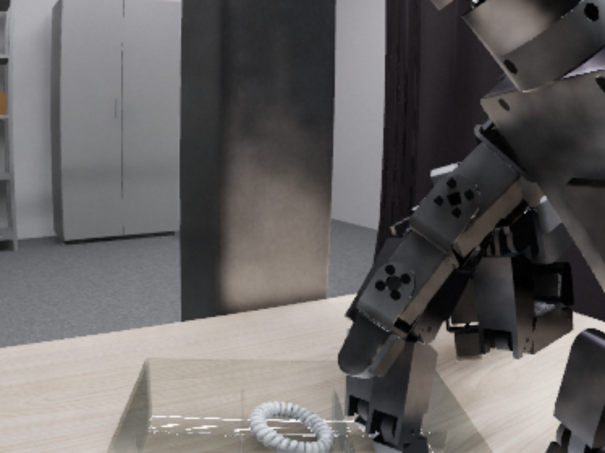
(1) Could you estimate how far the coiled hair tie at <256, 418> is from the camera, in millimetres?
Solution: I'd estimate 311 mm.
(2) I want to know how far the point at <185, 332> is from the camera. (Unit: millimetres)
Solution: The depth is 507 mm.
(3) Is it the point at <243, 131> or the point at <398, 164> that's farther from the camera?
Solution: My answer is the point at <398, 164>.
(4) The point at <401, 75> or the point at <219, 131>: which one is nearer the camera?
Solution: I'd say the point at <219, 131>.
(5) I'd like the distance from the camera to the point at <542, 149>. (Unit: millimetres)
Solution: I'd estimate 180 mm.
